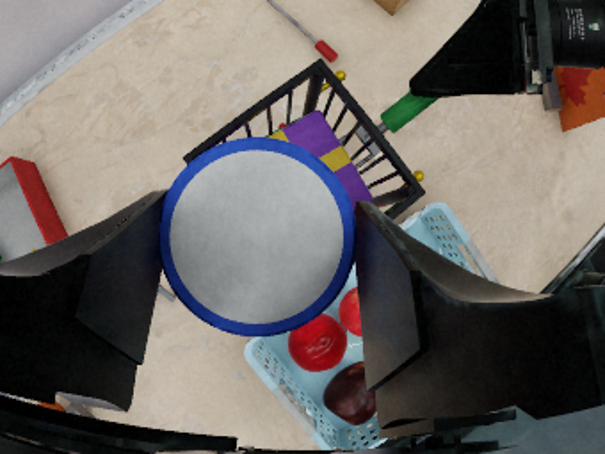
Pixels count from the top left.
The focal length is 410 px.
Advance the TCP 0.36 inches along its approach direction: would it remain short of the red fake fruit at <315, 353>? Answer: yep
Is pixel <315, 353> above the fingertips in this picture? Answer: nope
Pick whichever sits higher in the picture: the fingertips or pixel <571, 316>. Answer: the fingertips
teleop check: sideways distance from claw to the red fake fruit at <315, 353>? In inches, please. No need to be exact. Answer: right by 2 inches
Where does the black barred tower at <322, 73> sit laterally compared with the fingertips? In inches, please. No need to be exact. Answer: right by 1 inch
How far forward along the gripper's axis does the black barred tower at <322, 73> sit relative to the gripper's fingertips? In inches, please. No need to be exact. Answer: approx. 4 inches
